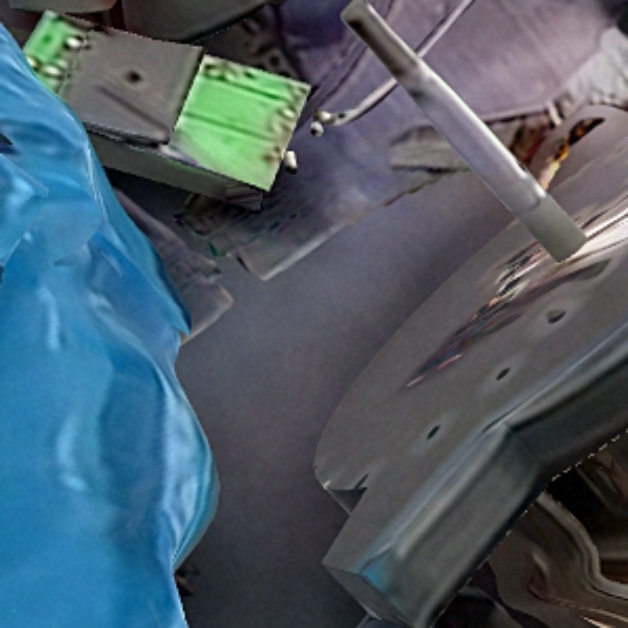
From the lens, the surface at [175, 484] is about 16.2 cm away.
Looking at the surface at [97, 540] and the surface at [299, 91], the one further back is the surface at [299, 91].
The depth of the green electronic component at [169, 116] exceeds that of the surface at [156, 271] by 3.6 cm.
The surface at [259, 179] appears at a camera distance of 24.3 cm.
